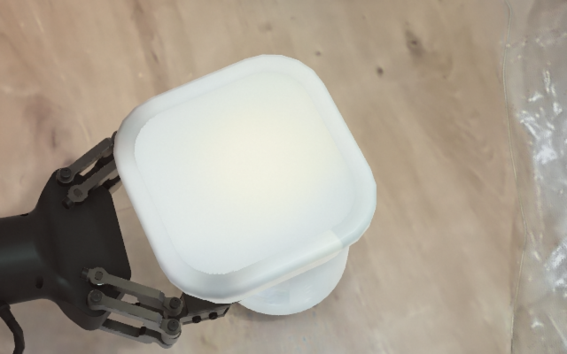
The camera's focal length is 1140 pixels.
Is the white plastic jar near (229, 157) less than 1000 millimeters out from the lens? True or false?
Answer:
true
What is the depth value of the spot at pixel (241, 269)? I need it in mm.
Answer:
581 millimeters
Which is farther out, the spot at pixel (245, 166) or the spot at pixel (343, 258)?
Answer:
the spot at pixel (343, 258)
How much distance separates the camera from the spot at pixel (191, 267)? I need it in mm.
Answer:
582 millimeters
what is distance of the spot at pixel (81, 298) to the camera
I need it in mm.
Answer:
632 millimeters
